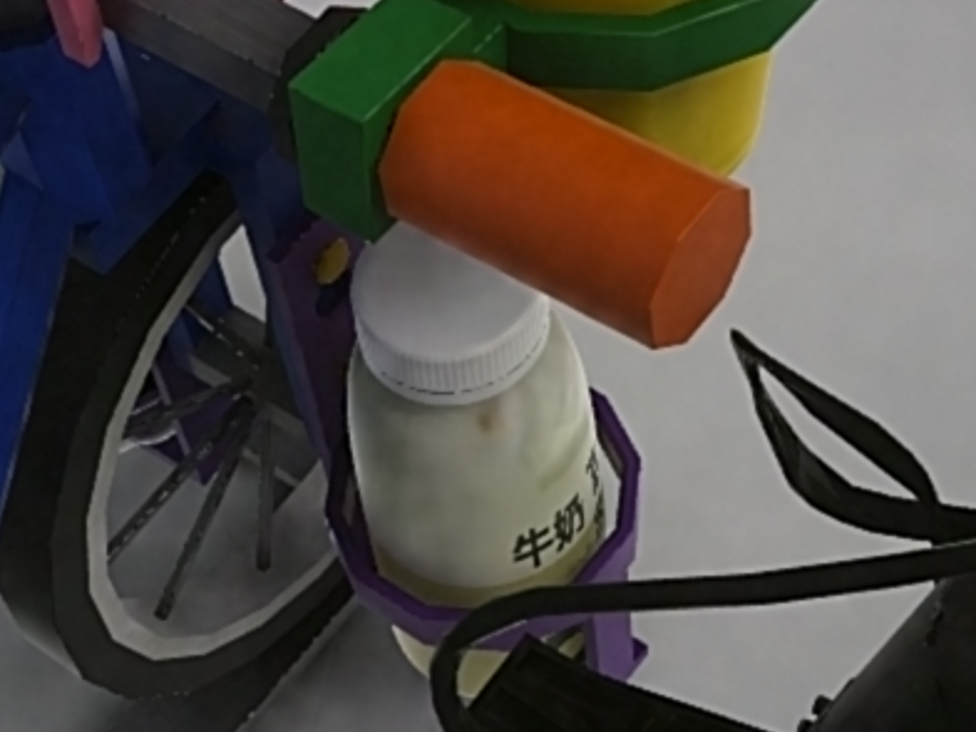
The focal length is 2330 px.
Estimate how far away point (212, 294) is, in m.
0.572
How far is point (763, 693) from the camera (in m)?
0.618
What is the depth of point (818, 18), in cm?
72.5
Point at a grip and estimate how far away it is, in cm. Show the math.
Location: (671, 217)
Edges: (392, 124), (729, 282)
Size in pixels = √((729 − 392)² + (282 − 124)²) = 372 px
Physical size ≈ 5.3 cm
Distance from the camera = focal length × physical size / size in pixels = 2330 × 5.3 / 372 = 33.2 cm
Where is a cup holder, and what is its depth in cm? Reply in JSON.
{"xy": [356, 115], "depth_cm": 33.3}
